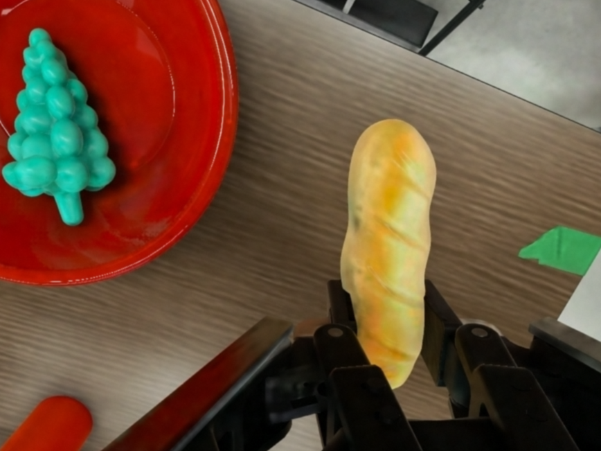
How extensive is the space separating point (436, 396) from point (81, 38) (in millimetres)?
274

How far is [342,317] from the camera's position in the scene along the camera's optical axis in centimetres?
13.6

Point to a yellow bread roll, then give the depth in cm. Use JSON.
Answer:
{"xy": [388, 341], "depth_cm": 15.0}

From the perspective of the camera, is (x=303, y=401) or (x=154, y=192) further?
(x=154, y=192)

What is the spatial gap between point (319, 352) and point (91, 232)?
0.459 feet

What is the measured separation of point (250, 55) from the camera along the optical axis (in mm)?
212

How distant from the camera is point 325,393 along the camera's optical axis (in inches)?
4.21

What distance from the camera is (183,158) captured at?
0.208m

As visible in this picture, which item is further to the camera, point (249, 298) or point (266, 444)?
point (249, 298)

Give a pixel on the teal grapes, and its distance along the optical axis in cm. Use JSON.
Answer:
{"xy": [46, 158], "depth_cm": 18.0}

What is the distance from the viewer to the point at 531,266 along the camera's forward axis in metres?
0.246

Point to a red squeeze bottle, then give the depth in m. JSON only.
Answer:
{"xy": [48, 431], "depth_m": 0.236}

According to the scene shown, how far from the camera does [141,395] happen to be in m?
0.266

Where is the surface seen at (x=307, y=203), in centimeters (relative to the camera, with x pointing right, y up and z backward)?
(0.4, 1.2, -23.4)

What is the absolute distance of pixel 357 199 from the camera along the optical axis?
5.59 inches

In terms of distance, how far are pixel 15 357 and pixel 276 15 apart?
0.783 feet

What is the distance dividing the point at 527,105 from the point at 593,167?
50 mm

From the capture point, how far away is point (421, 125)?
0.223 m

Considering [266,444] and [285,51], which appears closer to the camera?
[266,444]

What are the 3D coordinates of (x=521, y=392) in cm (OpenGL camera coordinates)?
(4.6, -3.5, -9.3)
